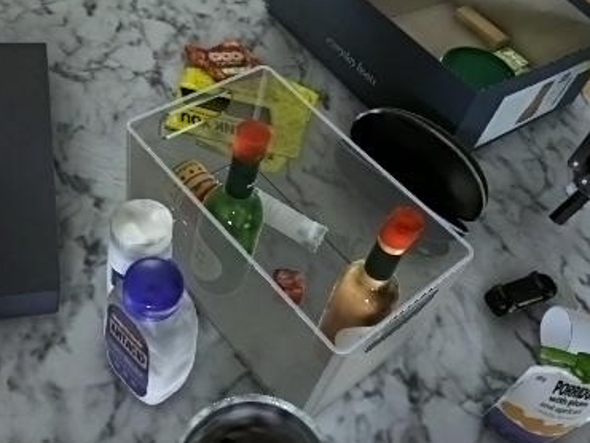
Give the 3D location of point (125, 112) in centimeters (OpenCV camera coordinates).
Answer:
(-17.7, -11.4, 74.2)

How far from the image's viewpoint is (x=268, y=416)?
45.5 cm

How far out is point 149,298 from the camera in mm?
457

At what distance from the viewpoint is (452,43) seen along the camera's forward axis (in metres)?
0.939

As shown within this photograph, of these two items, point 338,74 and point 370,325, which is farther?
point 338,74

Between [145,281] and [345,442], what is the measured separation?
0.219 meters

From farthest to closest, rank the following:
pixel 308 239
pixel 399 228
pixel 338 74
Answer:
pixel 338 74, pixel 308 239, pixel 399 228

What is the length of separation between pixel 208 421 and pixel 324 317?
0.160m

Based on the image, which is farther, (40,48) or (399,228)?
(40,48)

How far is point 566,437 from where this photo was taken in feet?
2.022

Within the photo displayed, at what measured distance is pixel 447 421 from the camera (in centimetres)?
60.2

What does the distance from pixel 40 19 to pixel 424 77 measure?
437 millimetres

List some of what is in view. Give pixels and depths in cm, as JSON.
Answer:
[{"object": "dark grey open box", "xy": [375, 11], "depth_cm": 74.9}, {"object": "blue capped bottle", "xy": [152, 360], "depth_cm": 49.0}, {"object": "white food pouch", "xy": [549, 408], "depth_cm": 54.9}, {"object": "cylindrical container", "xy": [275, 429], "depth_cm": 46.2}]

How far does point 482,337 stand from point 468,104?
22.5cm

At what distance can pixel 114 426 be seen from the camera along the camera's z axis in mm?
541

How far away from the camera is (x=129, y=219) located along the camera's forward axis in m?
0.539

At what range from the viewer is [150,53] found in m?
0.807

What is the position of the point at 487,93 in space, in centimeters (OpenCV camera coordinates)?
(19.0, -12.7, 70.6)
